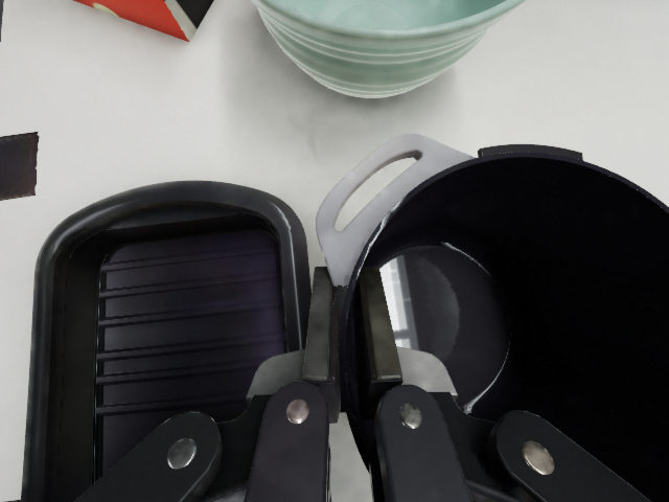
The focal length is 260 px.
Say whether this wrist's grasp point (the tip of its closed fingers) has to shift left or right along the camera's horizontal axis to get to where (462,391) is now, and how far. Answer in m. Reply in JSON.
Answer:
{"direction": "right", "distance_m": 0.066}

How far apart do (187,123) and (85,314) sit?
141mm

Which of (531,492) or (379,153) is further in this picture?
(379,153)

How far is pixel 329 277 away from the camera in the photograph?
3.11 inches

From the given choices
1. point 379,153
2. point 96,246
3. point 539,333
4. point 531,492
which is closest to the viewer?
point 531,492

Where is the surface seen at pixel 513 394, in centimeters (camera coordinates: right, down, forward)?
(9.3, 7.4, 13.6)

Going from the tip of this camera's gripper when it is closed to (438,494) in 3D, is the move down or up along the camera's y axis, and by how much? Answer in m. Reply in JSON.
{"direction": "down", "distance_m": 0.020}

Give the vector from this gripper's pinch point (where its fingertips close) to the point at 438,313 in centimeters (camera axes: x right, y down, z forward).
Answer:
(5.6, 2.0, 5.8)

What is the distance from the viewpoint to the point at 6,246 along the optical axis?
179 mm

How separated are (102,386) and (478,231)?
9.41 inches

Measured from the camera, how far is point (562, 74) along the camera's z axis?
0.629 feet

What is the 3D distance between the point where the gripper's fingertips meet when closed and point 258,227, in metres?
0.10

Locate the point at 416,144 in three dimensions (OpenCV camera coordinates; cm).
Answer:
(2.6, -3.3, 8.3)

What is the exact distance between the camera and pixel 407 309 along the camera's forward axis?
14.8 cm

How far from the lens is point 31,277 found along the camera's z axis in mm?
176

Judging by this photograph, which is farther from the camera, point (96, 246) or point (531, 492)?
point (96, 246)

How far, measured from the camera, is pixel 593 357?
111mm

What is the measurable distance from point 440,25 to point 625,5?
9.11 inches

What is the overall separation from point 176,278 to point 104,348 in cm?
6.1

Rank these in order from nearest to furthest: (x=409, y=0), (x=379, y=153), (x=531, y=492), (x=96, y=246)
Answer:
(x=531, y=492) → (x=379, y=153) → (x=96, y=246) → (x=409, y=0)

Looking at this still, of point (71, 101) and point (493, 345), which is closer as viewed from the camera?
point (493, 345)

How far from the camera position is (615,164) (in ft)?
0.59

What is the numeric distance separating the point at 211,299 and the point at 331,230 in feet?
0.41

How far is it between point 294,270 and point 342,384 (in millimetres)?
83

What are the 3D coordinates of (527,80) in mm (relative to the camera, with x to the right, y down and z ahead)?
(140, -124, 192)

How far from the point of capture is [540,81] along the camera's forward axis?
0.627ft

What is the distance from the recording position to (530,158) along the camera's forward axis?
7.9cm
